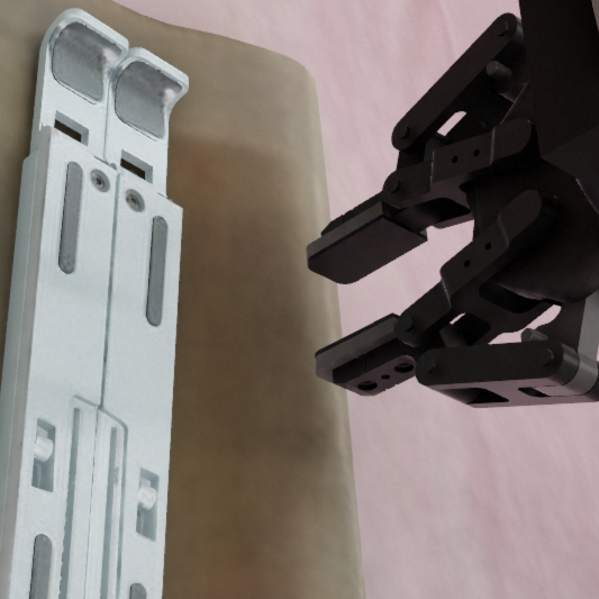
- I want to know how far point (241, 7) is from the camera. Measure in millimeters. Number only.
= 952
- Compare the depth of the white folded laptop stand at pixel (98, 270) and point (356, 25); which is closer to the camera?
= white folded laptop stand at pixel (98, 270)
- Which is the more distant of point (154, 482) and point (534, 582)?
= point (534, 582)
